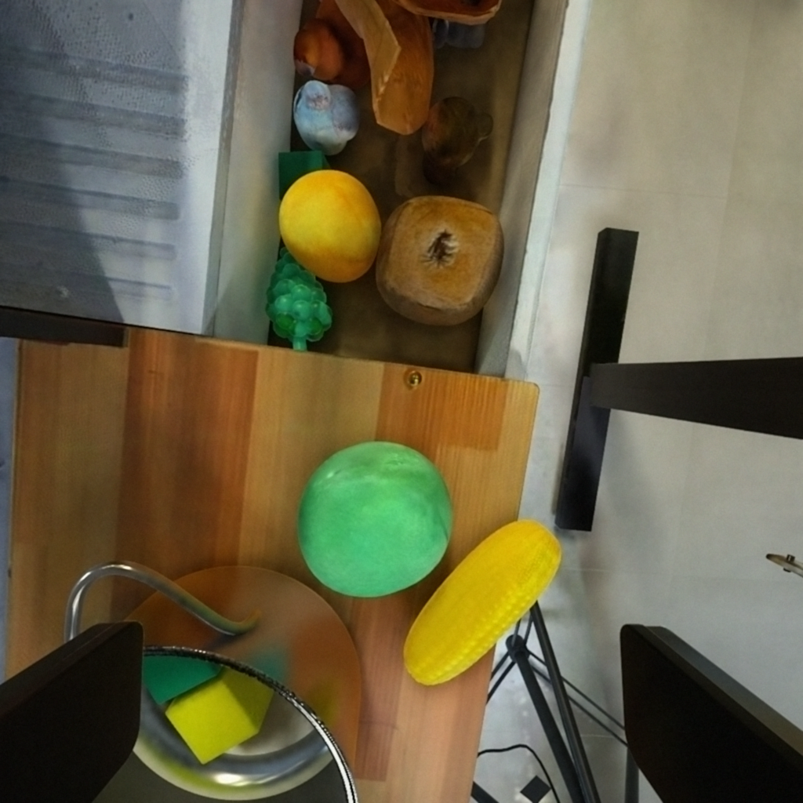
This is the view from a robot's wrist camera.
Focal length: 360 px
1. Determine the length of the long yellow toy at (499, 603). (Unit: cm) Number only.
8.9
2. Which is farther from the spot the photo was taken from, the long yellow toy at (499, 603) or the round yellow toy at (349, 223)?
round yellow toy
3. Not the length, the width: how wide is the round green toy at (402, 520) in cm? Number only.
5.5
